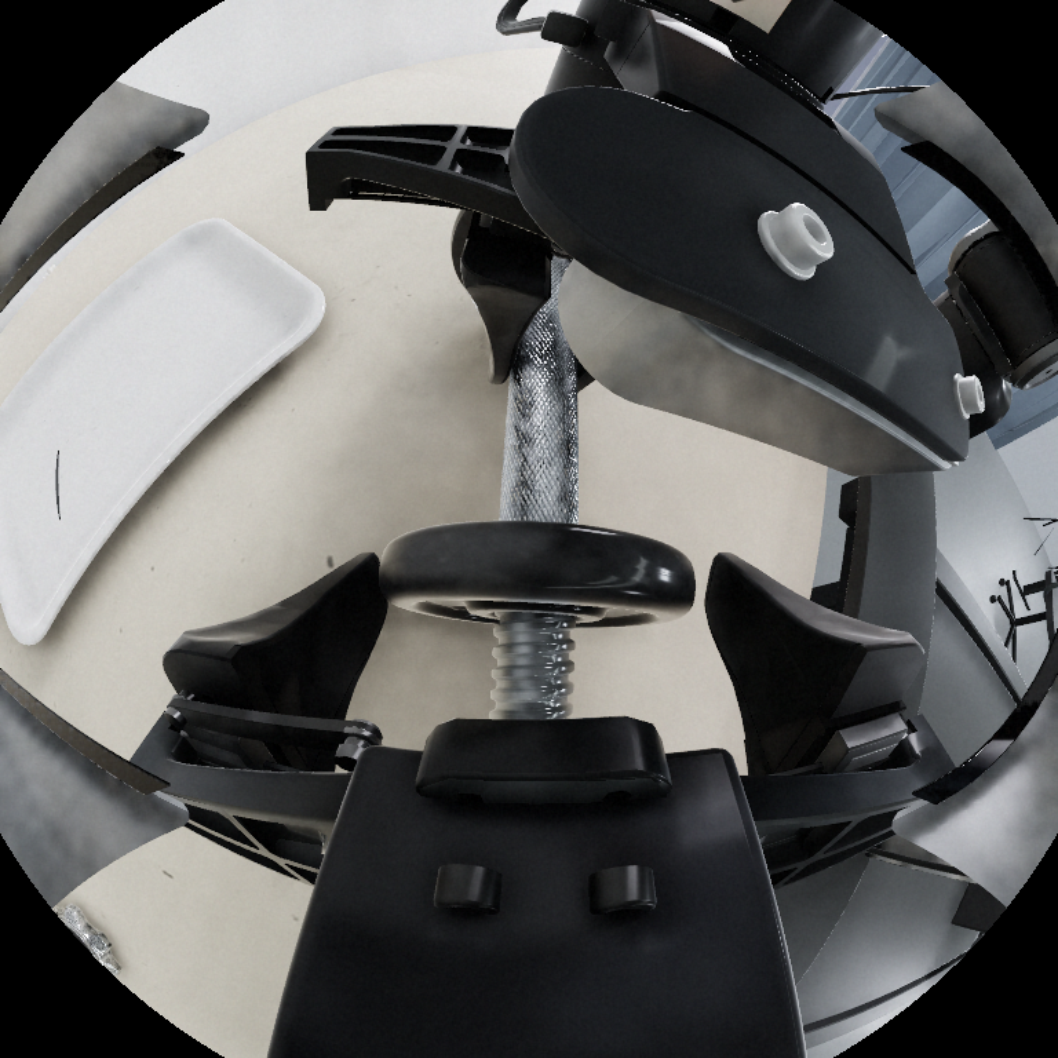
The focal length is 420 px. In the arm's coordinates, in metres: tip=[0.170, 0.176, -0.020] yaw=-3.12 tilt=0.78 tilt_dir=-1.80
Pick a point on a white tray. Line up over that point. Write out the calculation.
White tray: at (227, 314)
Going straight down, the gripper lands at: (538, 588)
Offset right in the image ≈ -0.177 m
Offset up in the image ≈ 0.146 m
Image right, in the arm's axes = (cos(yaw), sin(yaw)) = (cos(-3.12), sin(-3.12)) = (-1.000, -0.022)
Image up, in the arm's axes = (-sin(yaw), cos(yaw)) = (0.022, -1.000)
Move = offset right × image right + offset up × image up = -0.177 × (-1.000, -0.022) + 0.146 × (0.022, -1.000) = (0.180, -0.142) m
Target = tip + move = (0.170, 0.176) + (0.180, -0.142) = (0.350, 0.034) m
Distance to move = √(0.180² + (-0.142)²) = 0.229 m
Lined up before moving (within 0.02 m)? 0.229 ≥ 0.02, so no
